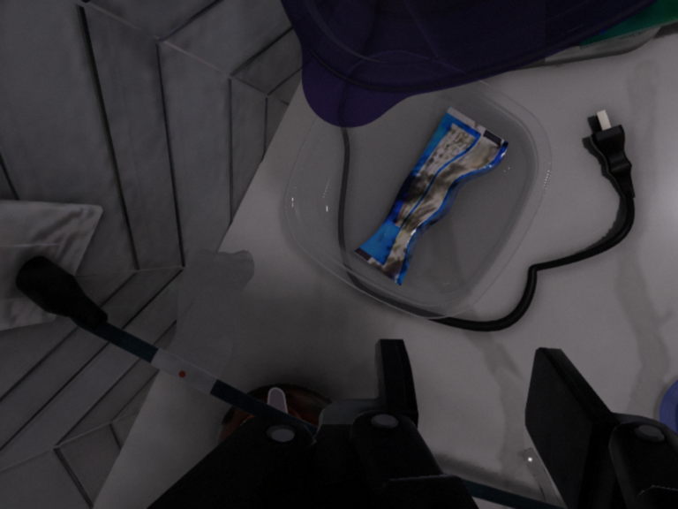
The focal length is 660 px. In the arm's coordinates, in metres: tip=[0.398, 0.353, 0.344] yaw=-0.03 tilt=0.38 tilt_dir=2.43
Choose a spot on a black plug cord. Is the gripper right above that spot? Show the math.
Black plug cord: at (613, 152)
Where the gripper would land: (516, 280)
Offset right in the picture ≈ 0.059 m
Offset up in the picture ≈ 0.095 m
Picture right, in the arm's axes = (cos(yaw), sin(yaw)) = (cos(-0.03), sin(-0.03)) = (1.000, -0.030)
Picture up, in the arm's axes = (-sin(yaw), cos(yaw)) = (0.030, 1.000)
Move = offset right * picture right + offset up * picture up = 0.059 * (1.000, -0.030) + 0.095 * (0.030, 1.000) = (0.062, 0.093) m
New position = tip + move = (0.398, 0.353) + (0.062, 0.093) = (0.460, 0.446) m
Length of the move = sqrt(0.062^2 + 0.093^2) = 0.112 m
Lined up (within 0.02 m)? 0.112 >= 0.02, so no
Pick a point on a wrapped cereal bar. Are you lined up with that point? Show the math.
Wrapped cereal bar: at (461, 136)
Where the gripper would land: (516, 280)
Offset right in the picture ≈ -0.045 m
Offset up in the picture ≈ 0.104 m
Picture right, in the arm's axes = (cos(yaw), sin(yaw)) = (cos(-0.03), sin(-0.03)) = (1.000, -0.030)
Picture up, in the arm's axes = (-sin(yaw), cos(yaw)) = (0.030, 1.000)
Move = offset right * picture right + offset up * picture up = -0.045 * (1.000, -0.030) + 0.104 * (0.030, 1.000) = (-0.042, 0.105) m
New position = tip + move = (0.398, 0.353) + (-0.042, 0.105) = (0.356, 0.458) m
Length of the move = sqrt((-0.042)^2 + 0.105^2) = 0.113 m
Lined up (within 0.02 m)? 0.113 >= 0.02, so no
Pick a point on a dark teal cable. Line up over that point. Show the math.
Dark teal cable: at (203, 353)
Where the gripper would land: (516, 280)
Offset right in the picture ≈ -0.161 m
Offset up in the picture ≈ -0.040 m
Picture right, in the arm's axes = (cos(yaw), sin(yaw)) = (cos(-0.03), sin(-0.03)) = (1.000, -0.030)
Picture up, in the arm's axes = (-sin(yaw), cos(yaw)) = (0.030, 1.000)
Move = offset right * picture right + offset up * picture up = -0.161 * (1.000, -0.030) + (-0.040) * (0.030, 1.000) = (-0.162, -0.035) m
New position = tip + move = (0.398, 0.353) + (-0.162, -0.035) = (0.236, 0.318) m
Length of the move = sqrt((-0.162)^2 + (-0.035)^2) = 0.166 m
Lined up before the move (within 0.02 m)? 0.166 >= 0.02, so no
